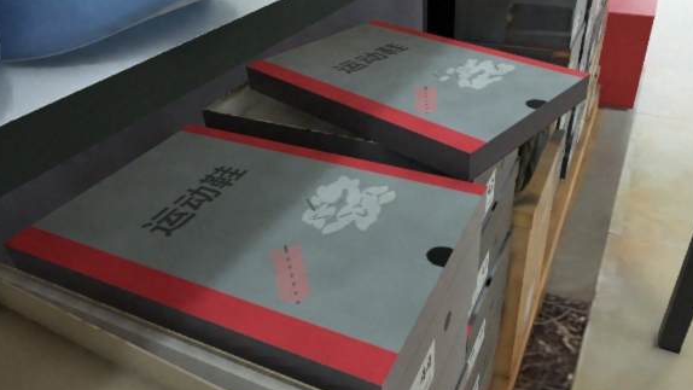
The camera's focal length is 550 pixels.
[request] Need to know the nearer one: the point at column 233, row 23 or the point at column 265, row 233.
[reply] The point at column 233, row 23
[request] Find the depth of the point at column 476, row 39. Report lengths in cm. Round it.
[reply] Roughly 119cm
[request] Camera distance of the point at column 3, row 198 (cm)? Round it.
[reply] Roughly 79cm
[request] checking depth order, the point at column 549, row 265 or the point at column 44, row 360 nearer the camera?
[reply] The point at column 44, row 360
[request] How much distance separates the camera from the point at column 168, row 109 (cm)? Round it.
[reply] Roughly 102cm
